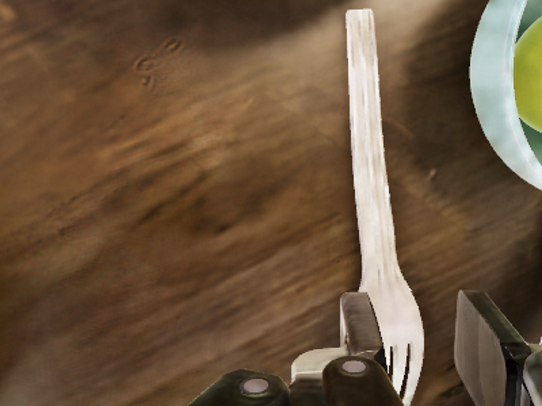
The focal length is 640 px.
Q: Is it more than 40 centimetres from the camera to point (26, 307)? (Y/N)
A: N.
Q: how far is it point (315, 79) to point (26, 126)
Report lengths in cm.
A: 9.6
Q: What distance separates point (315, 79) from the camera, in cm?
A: 22.3
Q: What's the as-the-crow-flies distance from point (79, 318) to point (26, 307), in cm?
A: 1.7
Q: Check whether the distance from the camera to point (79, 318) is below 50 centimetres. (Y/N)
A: Y.
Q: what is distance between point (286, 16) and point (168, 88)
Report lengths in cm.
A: 4.6
